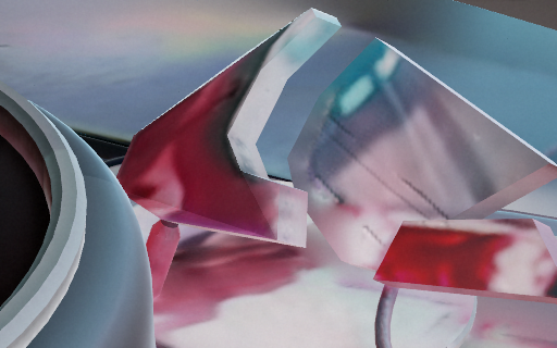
- Report the depth value at the surface at column 400, row 331. No need to be exact.
- Approximately 30 centimeters.
- how far is the surface at column 257, row 131 from the surface at column 495, row 284 in real life
No need to be exact.
- I get 7 centimeters.
- please estimate depth for the surface at column 351, row 77
No need to be exact.
- Around 32 centimeters.
- Which is the far one, the surface at column 45, row 250 or the surface at column 257, row 131?
- The surface at column 257, row 131.
- Estimate the true distance between the surface at column 351, row 77 and the surface at column 384, row 240. No need to be exact.
- Approximately 5 centimeters.
- Report the depth value at the surface at column 495, row 284. No need to be exact.
- About 28 centimeters from the camera.
- How far is the surface at column 509, row 230 from where the picture was taken? No need to be exact.
- Looks like 29 centimeters.
